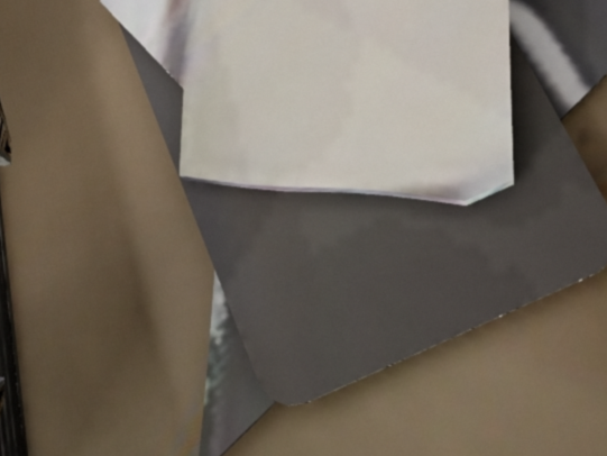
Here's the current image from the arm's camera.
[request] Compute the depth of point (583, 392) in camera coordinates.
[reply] 0.236 m
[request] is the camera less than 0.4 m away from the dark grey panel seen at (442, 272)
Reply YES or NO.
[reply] YES
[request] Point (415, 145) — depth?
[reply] 0.246 m
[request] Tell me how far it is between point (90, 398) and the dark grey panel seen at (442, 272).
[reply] 0.122 m
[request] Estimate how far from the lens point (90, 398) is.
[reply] 0.270 m
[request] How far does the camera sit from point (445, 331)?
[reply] 0.238 m
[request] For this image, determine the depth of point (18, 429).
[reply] 0.268 m
